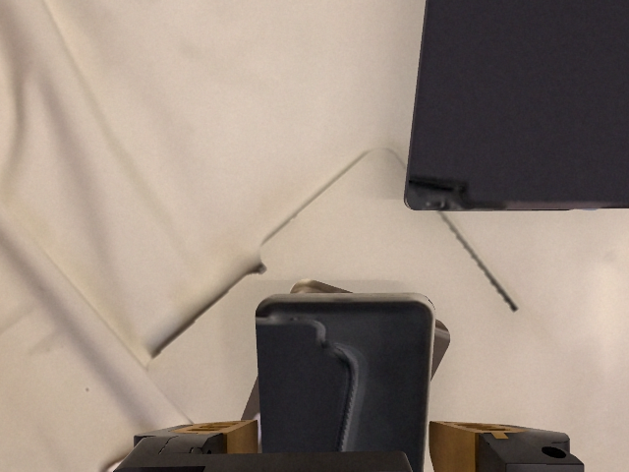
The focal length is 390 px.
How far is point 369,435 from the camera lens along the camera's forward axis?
0.166 m

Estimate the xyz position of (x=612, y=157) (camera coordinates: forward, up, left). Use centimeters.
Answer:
(13.6, 2.8, -10.6)

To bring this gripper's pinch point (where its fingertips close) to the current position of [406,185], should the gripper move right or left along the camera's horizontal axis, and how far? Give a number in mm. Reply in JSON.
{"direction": "right", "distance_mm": 21}

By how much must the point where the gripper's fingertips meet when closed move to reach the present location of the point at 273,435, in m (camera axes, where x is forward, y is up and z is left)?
(-0.005, 0.005, 0.030)

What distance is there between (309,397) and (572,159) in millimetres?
136

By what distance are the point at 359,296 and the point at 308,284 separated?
24 millimetres

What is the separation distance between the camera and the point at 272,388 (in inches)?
6.42

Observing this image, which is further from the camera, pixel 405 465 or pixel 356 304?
pixel 356 304

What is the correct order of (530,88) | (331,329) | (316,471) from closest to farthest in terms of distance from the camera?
(316,471) < (530,88) < (331,329)

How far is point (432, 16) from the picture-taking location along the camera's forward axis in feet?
0.431

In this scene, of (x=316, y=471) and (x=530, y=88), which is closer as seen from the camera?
(x=316, y=471)

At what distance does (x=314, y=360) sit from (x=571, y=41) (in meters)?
0.149

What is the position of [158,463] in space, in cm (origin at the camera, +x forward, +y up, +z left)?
(9.3, -5.3, 3.6)

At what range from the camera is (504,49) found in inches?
5.19

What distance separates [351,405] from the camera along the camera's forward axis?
0.536 feet

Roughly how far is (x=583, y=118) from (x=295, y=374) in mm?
144

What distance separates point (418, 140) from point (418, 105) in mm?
12

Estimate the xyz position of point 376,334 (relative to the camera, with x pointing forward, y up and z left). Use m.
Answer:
(0.157, -0.040, -0.025)

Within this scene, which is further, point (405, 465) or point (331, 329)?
point (331, 329)

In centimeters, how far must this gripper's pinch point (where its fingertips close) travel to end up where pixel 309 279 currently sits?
7.2

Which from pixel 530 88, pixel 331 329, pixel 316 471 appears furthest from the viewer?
pixel 331 329

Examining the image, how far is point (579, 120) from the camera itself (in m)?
0.134

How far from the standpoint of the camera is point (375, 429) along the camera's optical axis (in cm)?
16.5

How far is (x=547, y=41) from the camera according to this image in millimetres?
131

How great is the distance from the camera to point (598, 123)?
0.134 metres

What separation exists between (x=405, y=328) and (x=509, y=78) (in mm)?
100
